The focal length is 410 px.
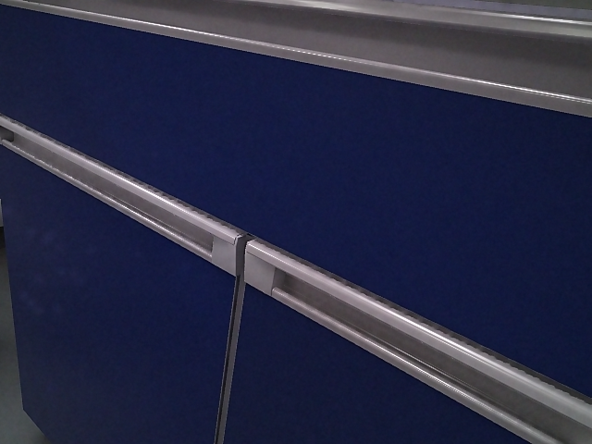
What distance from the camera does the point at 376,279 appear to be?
0.755 ft

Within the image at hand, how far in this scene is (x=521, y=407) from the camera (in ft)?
0.693

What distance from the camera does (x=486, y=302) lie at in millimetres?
198

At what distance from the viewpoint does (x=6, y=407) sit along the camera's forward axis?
754 mm

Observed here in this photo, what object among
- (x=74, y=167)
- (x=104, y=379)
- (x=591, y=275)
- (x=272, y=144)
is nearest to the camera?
(x=591, y=275)

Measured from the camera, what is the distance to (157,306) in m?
0.365

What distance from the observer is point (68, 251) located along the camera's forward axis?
44.1 centimetres

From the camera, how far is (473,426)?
216 mm

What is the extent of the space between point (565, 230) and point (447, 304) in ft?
0.212

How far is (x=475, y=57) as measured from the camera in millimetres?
189

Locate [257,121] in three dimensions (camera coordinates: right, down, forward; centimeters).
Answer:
(-2.4, -6.2, 25.5)

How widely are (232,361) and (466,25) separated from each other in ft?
0.901

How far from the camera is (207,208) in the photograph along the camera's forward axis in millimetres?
299

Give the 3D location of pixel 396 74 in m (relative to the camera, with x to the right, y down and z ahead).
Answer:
(0.049, -0.071, 0.198)

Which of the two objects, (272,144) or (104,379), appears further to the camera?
(104,379)

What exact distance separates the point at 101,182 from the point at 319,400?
28.5 cm

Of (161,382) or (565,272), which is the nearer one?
(565,272)

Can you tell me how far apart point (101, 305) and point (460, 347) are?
36.0cm

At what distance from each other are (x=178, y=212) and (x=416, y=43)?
0.662ft

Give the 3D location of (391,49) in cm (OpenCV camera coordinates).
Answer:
(4.9, -8.8, 21.0)

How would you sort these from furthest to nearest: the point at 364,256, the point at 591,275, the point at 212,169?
the point at 212,169, the point at 364,256, the point at 591,275

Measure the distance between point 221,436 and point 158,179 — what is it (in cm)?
22.6

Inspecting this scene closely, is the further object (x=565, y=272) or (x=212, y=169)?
(x=212, y=169)
